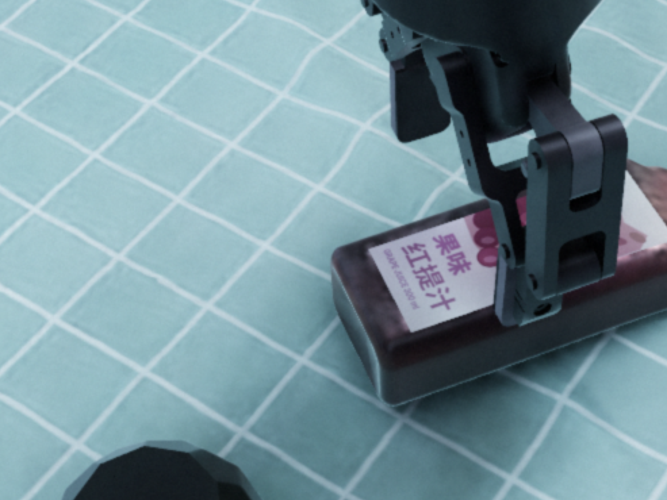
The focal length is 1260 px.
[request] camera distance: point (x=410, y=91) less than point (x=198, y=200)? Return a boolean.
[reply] true
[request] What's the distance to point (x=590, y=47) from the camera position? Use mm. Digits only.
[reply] 596
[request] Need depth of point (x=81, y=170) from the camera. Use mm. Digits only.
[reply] 565
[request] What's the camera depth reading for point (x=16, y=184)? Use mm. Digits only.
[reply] 561
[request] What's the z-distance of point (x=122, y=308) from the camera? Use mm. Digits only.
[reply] 516
